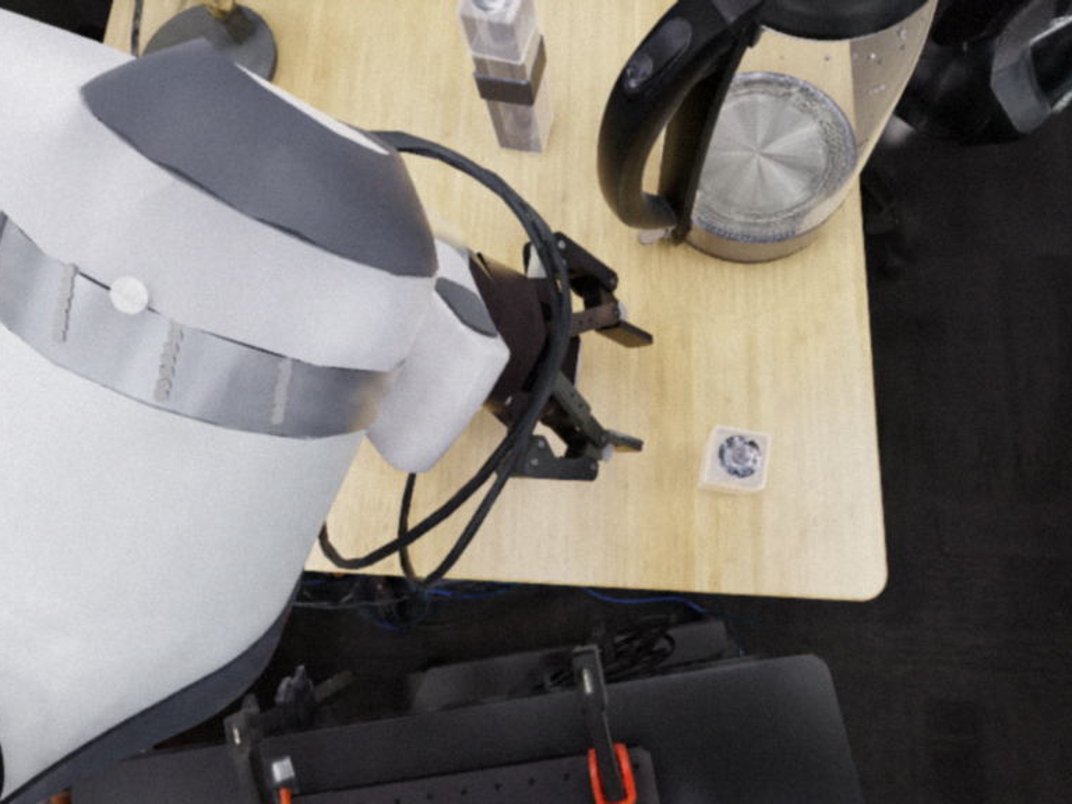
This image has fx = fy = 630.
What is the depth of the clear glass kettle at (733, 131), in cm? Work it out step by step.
True size ≈ 18.2 cm
Endpoints: (599, 131), (881, 131)
Size in pixels = 881 - 599 = 282 px
Distance = focal length × true size / size in pixels = 630 × 18.2 / 282 = 40.7 cm
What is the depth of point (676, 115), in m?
0.406
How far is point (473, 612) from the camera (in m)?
1.258
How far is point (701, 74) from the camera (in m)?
0.343
